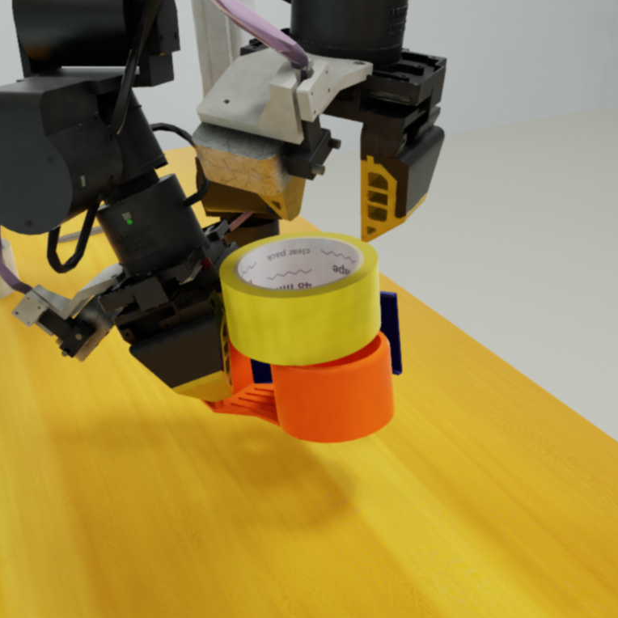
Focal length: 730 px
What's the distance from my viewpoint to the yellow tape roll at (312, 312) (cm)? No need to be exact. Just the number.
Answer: 42
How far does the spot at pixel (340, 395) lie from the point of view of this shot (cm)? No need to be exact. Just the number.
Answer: 43
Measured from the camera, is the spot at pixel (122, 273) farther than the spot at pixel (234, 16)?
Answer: yes
